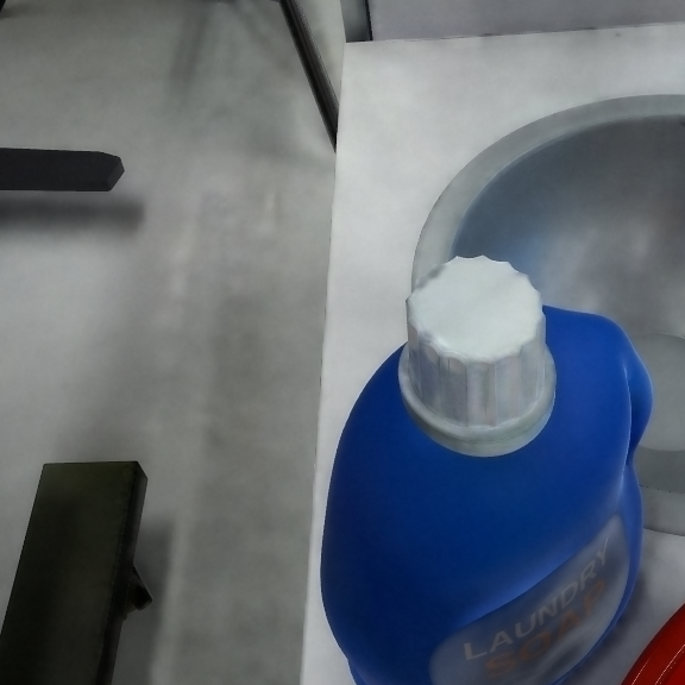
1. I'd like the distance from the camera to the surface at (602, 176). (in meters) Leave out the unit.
0.348
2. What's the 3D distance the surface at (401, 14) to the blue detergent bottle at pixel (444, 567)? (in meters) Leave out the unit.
0.259
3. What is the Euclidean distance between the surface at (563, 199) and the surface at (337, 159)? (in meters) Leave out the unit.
0.083
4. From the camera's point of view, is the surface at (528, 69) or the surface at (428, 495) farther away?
surface at (528, 69)
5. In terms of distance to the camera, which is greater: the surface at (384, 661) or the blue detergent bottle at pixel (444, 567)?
surface at (384, 661)
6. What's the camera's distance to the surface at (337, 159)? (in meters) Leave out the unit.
0.339
